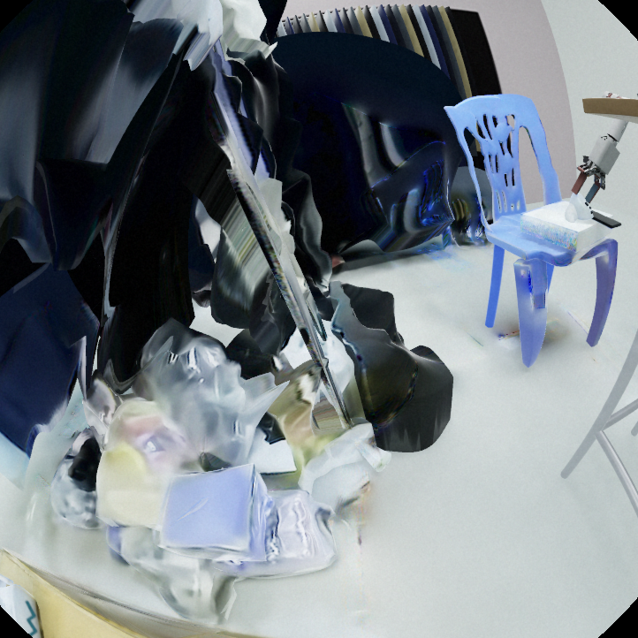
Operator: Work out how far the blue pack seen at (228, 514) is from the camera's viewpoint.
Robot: 43.5 centimeters
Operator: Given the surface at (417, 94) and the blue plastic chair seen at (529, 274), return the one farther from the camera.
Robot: The surface at (417, 94)
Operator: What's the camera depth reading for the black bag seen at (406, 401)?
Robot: 59.7 centimeters
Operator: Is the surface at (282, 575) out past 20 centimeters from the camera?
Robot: Yes
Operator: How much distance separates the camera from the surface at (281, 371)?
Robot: 63.1 centimeters
